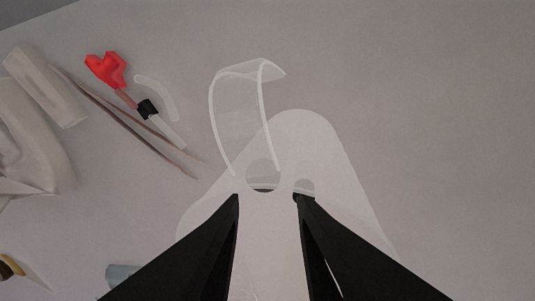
(1) How far does the arm still need to advance before the fingertips are even with the off-white rectangular block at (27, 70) in cm?
Solution: Approx. 12.9 cm.
(2) If I wanted my jaws lined up with the off-white rectangular block, how far would I slide sideways in cm?
Solution: 24.4 cm left.
(3) Figure out whether the surface at (37, 149) lies left or right of the hand.
Solution: Left.
(4) distance gripper fingertips→the surface at (5, 153) in cm?
Solution: Approx. 37.4 cm.
